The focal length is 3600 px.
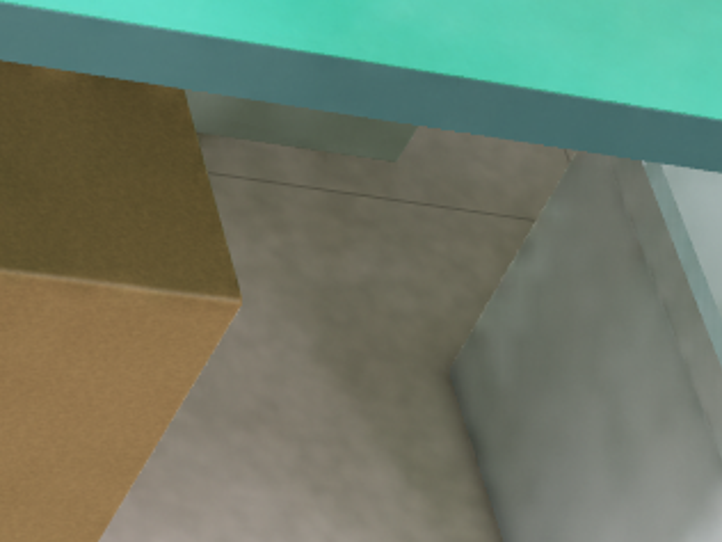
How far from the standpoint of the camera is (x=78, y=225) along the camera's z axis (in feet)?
6.843

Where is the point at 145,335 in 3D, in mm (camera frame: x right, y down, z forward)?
(-126, 37, 2104)

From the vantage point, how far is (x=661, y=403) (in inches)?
91.97

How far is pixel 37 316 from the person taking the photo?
6.787ft

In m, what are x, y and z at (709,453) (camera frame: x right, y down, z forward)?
(0.219, 0.115, 2.278)

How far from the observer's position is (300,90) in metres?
1.378

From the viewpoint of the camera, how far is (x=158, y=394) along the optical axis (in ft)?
7.048

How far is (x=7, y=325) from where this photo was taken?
2069 mm

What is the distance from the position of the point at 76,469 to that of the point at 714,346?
40.8cm

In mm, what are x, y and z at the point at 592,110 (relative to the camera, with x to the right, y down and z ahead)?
(92, -63, 1426)

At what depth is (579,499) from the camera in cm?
242.3

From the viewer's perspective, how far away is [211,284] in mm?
2100

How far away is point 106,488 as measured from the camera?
220.5 centimetres
